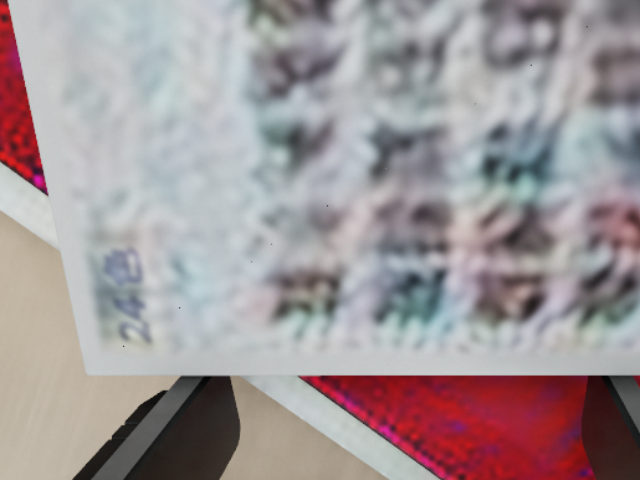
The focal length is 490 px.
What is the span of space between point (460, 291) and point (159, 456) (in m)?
0.060

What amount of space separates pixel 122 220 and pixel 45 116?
0.021 meters

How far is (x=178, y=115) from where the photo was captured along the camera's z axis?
98 millimetres

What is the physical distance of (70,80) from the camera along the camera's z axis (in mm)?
102

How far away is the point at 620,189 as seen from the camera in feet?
0.260

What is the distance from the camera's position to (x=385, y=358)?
3.70 inches

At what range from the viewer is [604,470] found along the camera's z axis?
0.082 metres

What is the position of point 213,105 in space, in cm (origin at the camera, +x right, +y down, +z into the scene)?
(-1.6, -2.2, 9.6)

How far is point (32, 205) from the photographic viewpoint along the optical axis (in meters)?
0.162

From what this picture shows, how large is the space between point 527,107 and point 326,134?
0.117 feet

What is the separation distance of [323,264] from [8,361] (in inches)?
4.88

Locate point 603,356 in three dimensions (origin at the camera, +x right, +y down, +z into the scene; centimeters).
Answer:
(5.5, 2.3, 8.3)

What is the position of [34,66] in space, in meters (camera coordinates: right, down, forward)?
(-0.045, -0.028, 0.103)

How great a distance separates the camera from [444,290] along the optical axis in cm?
9.0

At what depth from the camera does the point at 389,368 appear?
3.71 inches

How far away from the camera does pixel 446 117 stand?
8.6 centimetres
